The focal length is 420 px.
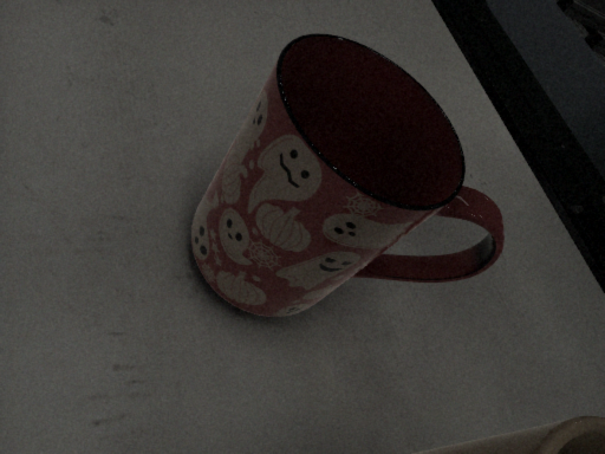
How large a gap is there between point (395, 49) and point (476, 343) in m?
0.333

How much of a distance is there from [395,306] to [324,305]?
5.6 centimetres

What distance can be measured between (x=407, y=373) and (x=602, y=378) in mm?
211

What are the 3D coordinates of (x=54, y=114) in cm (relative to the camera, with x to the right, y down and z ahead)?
(-13.7, -6.2, 23.3)

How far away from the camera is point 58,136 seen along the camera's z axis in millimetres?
228

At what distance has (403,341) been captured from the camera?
0.271 m

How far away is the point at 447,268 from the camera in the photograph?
0.214 metres

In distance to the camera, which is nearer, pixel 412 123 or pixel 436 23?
pixel 412 123

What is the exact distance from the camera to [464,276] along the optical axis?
205 mm

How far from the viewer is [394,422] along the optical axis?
0.782ft

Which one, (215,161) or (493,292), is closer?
(215,161)

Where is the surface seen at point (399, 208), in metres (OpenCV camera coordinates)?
(0.033, -0.006, 0.144)

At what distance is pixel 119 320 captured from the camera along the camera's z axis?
19.6 centimetres

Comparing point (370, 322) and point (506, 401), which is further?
point (506, 401)

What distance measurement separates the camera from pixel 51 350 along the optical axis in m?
0.178

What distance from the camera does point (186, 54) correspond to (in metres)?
0.307

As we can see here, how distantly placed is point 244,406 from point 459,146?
6.16 inches

